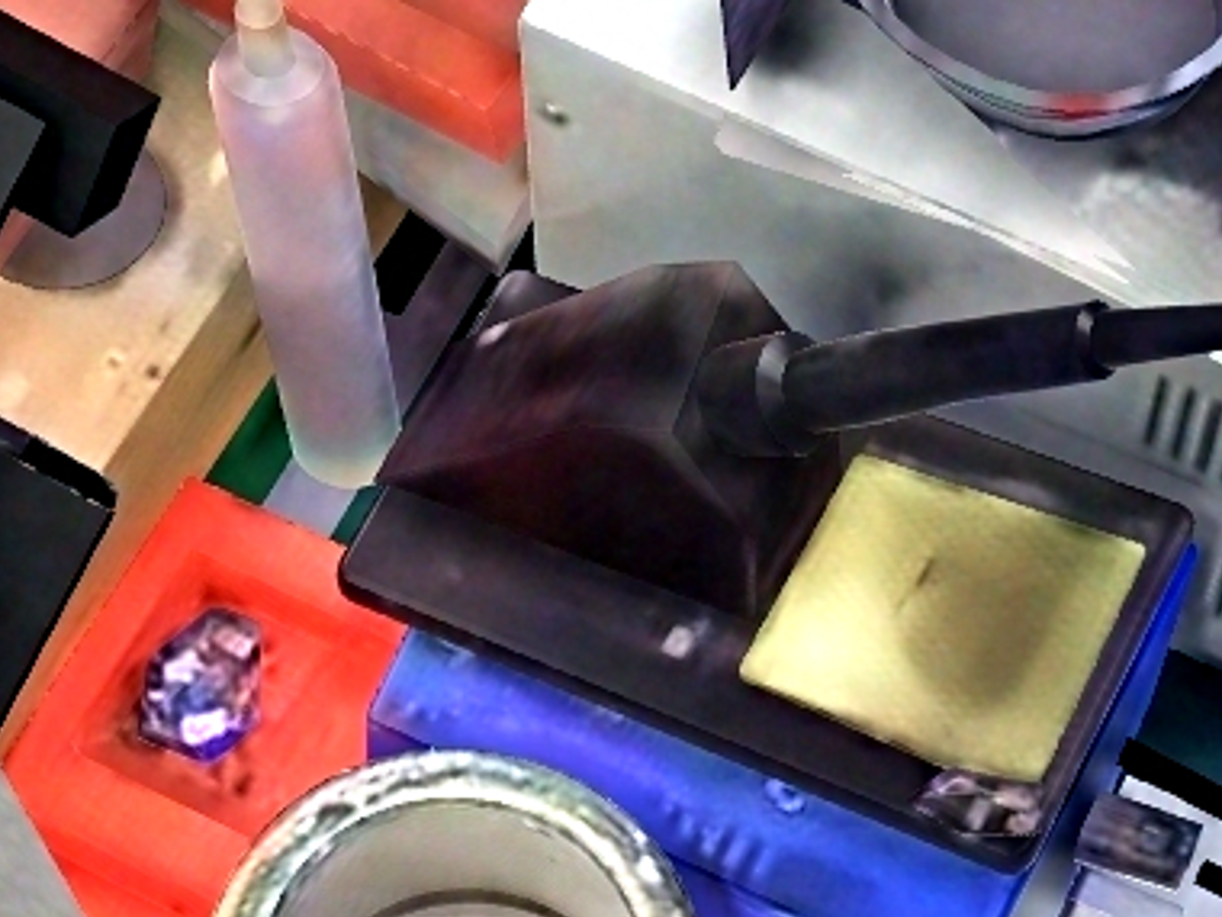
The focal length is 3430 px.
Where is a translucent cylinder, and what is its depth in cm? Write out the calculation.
Location: (287, 146)
Edge pixels: (248, 254), (366, 231)
Apparent size = √((366 − 248)² + (254 − 231)²) = 120 px
Real size ≈ 2.6 cm
Depth = focal length × real size / apparent size = 3430 × 2.6 / 120 = 74.3 cm
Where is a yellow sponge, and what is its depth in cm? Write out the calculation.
Location: (927, 635)
Edge pixels: (804, 552), (1090, 678)
Apparent size = √((1090 − 804)² + (678 − 552)²) = 313 px
Real size ≈ 6.4 cm
Depth = focal length × real size / apparent size = 3430 × 6.4 / 313 = 70.1 cm
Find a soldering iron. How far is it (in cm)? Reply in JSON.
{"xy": [882, 374], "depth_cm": 62.4}
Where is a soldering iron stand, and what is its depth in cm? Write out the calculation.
Location: (554, 567)
Edge pixels: (428, 383), (1125, 678)
Apparent size = √((1125 − 428)² + (678 − 383)²) = 757 px
Real size ≈ 15.8 cm
Depth = focal length × real size / apparent size = 3430 × 15.8 / 757 = 71.6 cm
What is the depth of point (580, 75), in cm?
71.0
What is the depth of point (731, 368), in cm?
65.4
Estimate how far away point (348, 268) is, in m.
0.743
